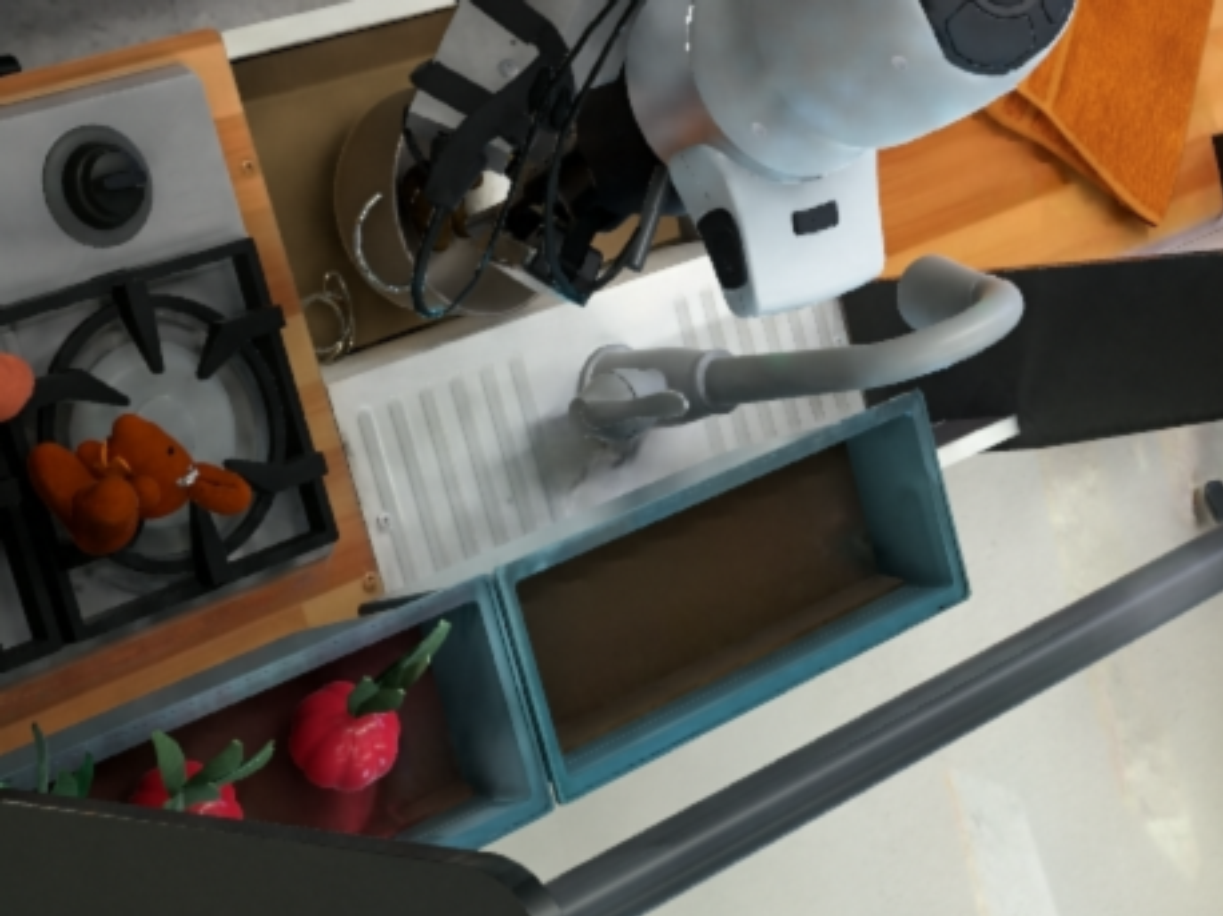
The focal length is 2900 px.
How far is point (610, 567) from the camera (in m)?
1.23
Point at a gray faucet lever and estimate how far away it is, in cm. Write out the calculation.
Pixel: (610, 393)
Endpoints: (571, 426), (667, 382)
Apparent span = sqrt((667 - 571)^2 + (426 - 382)^2) = 106 px
Actual span: about 5.1 cm
Distance = focal length * actual span / apparent span = 2900 * 5.1 / 106 = 139.5 cm
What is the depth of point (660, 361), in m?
1.36
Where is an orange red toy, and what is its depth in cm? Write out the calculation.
Pixel: (105, 484)
Endpoints: (119, 416), (151, 520)
Apparent span = sqrt((151 - 119)^2 + (520 - 416)^2) = 109 px
Actual span: about 4.5 cm
Distance = focal length * actual span / apparent span = 2900 * 4.5 / 109 = 119.7 cm
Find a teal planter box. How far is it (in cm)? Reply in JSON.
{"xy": [481, 701], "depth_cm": 114.9}
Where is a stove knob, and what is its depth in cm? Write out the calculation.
Pixel: (108, 201)
Endpoints: (83, 224), (122, 147)
Apparent span = sqrt((122 - 83)^2 + (224 - 147)^2) = 86 px
Actual span: about 3.5 cm
Distance = focal length * actual span / apparent span = 2900 * 3.5 / 86 = 118.0 cm
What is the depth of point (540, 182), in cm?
116.0
